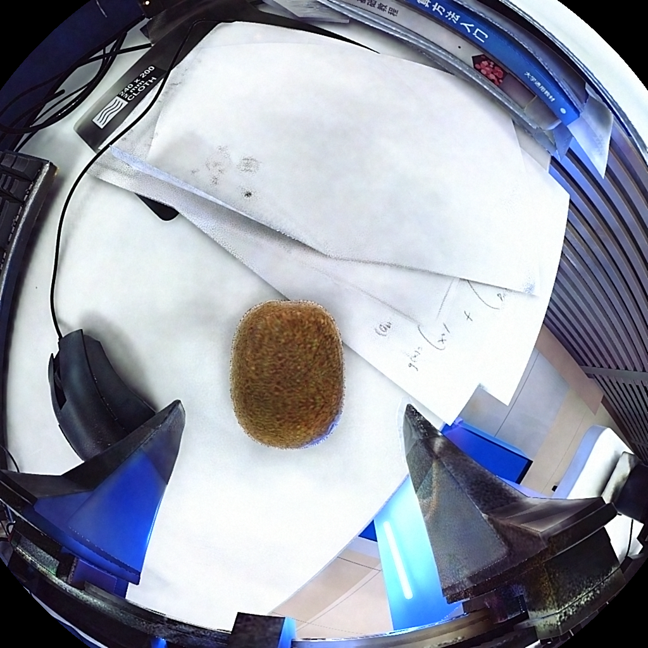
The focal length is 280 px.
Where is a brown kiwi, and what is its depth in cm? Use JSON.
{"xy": [270, 394], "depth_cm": 9.8}
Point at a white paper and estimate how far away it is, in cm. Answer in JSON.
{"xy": [463, 202], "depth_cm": 15.8}
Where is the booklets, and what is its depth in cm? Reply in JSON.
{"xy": [400, 33], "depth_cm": 14.8}
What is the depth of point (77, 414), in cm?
10.8
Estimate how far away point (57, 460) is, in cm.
13.9
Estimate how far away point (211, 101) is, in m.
0.148
